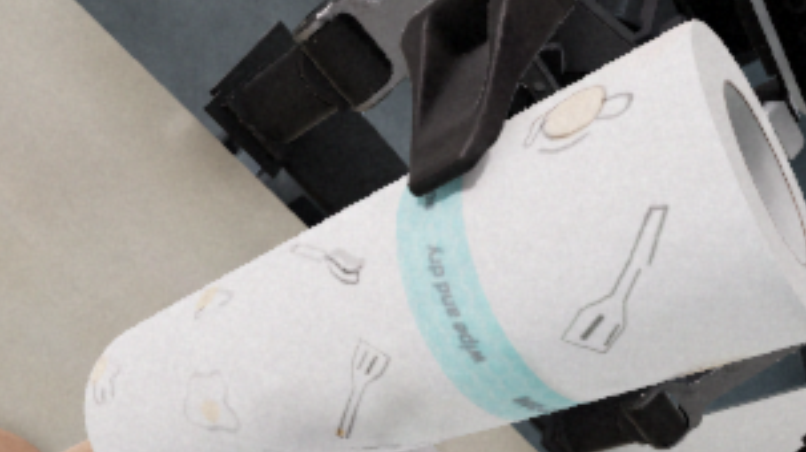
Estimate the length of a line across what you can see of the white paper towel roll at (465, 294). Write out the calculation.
True size ≈ 24.8 cm
Edges: (90, 444), (789, 165)
Apparent size = √((789 − 90)² + (444 − 165)²) = 753 px
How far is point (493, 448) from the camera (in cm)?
91.3
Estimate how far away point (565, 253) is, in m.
0.15
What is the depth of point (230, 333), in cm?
21.7
